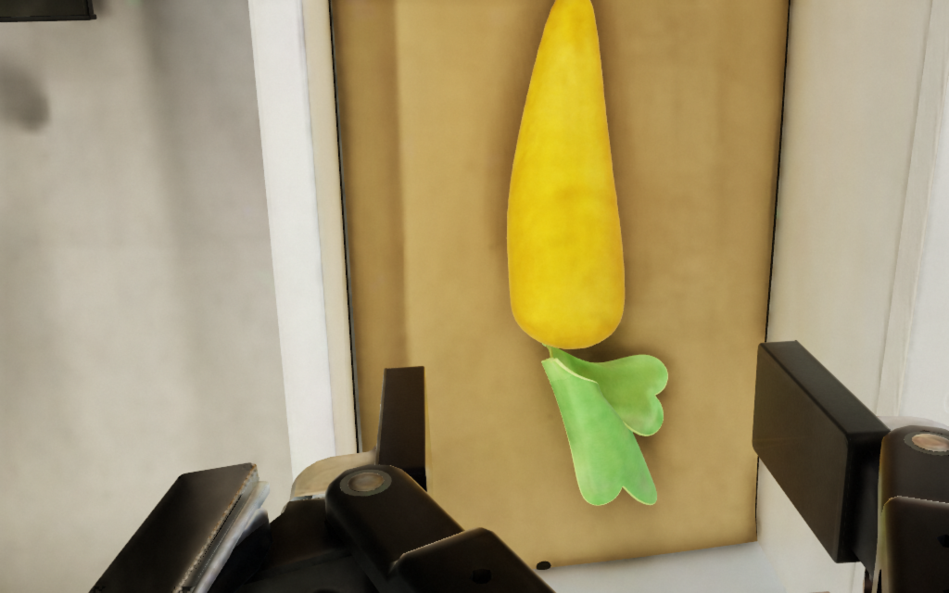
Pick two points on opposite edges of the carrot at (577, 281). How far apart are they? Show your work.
Real span ≈ 13.8 cm
Edge pixels: (533, 67), (620, 491)
Apparent span = √((620 - 533)² + (491 - 67)²) = 433 px
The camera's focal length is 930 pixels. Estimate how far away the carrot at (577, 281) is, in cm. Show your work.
Distance = focal length × real span / apparent span = 930 × 13.8 / 433 = 29.6 cm
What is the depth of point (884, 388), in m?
0.249
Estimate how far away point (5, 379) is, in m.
0.828
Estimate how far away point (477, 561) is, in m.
0.096
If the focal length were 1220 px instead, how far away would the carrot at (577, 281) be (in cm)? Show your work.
Distance = focal length × real span / apparent span = 1220 × 13.8 / 433 = 38.9 cm
